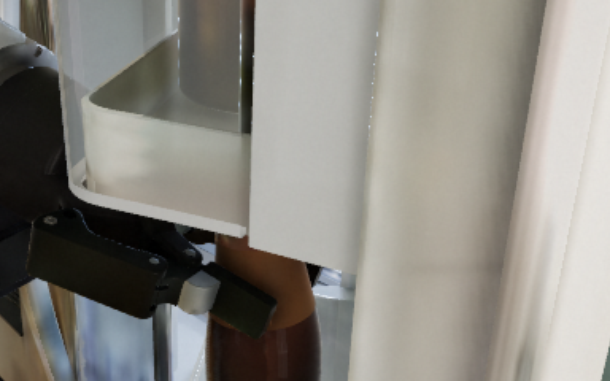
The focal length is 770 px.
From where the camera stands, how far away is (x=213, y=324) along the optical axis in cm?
36.7

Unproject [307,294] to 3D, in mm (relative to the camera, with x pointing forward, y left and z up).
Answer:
(368, -2, -50)

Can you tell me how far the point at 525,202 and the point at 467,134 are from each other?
0.021 metres

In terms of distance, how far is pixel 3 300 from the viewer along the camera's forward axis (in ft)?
3.767

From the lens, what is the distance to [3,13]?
784mm

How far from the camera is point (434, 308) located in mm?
194

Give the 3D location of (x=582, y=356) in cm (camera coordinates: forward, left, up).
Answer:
(14.9, -5.6, -3.3)

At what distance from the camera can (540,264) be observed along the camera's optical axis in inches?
6.08

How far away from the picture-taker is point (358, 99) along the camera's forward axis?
0.589 feet

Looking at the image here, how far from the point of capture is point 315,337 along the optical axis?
14.70 inches

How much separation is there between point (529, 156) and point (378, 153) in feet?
0.112

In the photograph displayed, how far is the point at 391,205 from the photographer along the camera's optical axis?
18.2cm

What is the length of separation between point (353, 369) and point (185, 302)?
6.24 inches

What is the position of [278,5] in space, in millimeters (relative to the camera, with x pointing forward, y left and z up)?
(182, 6, 43)

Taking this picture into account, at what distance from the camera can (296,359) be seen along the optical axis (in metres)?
0.364

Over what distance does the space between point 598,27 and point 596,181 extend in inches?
1.07
